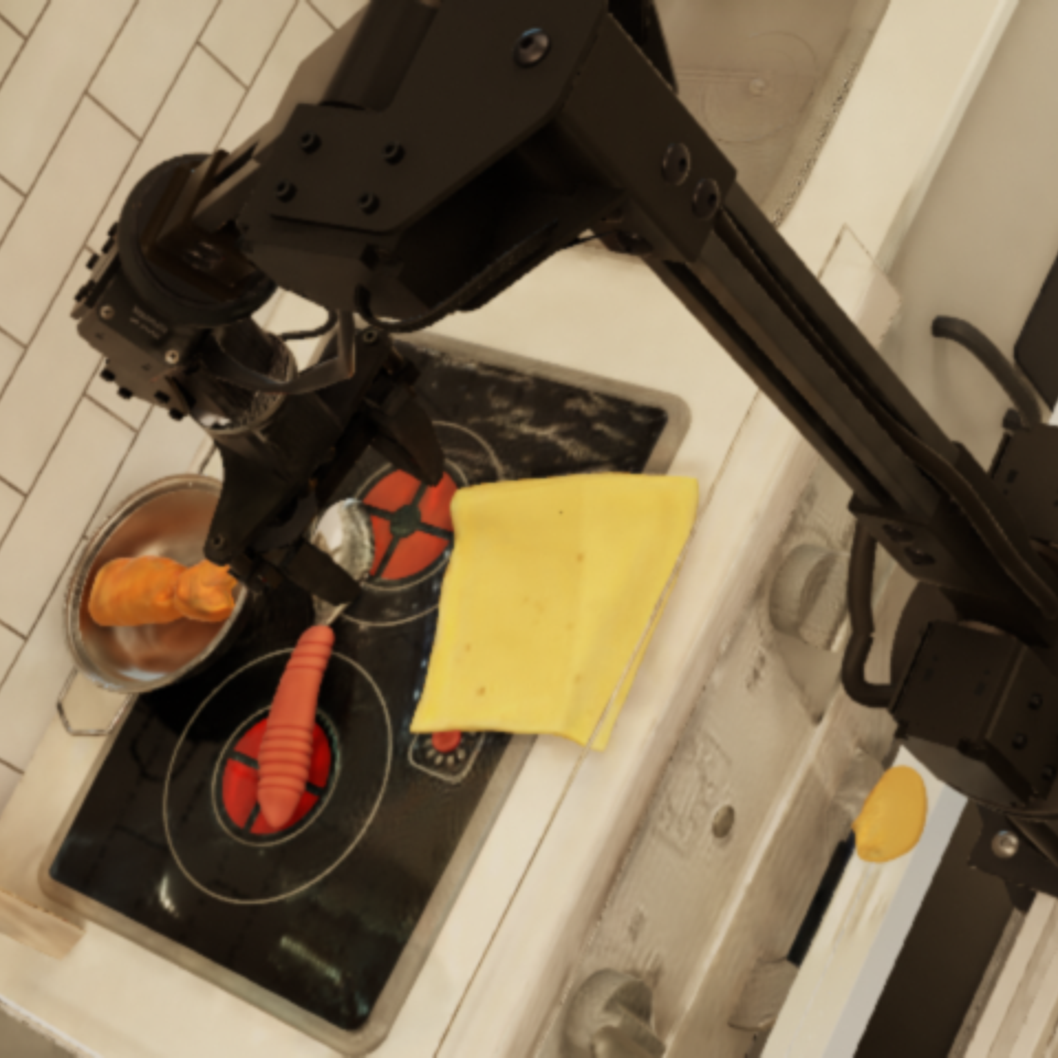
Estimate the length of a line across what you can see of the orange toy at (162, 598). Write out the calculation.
Actual span ≈ 2.7 cm
Edge pixels: (162, 558), (162, 623)
Span in the image = 623 − 558 = 65 px
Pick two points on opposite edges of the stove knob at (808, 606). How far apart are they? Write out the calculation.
Actual span ≈ 3.8 cm
Edge pixels: (807, 643), (811, 544)
Span in the image = √((811 − 807)² + (643 − 544)²) = 99 px
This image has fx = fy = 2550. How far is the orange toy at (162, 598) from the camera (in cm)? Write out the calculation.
Depth = focal length × actual span ÷ span in the image = 2550 × 2.7 ÷ 65 = 105.9 cm
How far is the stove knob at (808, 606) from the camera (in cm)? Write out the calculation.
Depth = focal length × actual span ÷ span in the image = 2550 × 3.8 ÷ 99 = 97.9 cm
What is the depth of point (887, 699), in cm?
72.7
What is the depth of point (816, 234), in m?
0.986
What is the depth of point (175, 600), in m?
1.043
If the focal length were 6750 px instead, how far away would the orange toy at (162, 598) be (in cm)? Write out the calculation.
Depth = focal length × actual span ÷ span in the image = 6750 × 2.7 ÷ 65 = 280.4 cm
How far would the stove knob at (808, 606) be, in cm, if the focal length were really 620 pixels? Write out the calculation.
Depth = focal length × actual span ÷ span in the image = 620 × 3.8 ÷ 99 = 23.8 cm
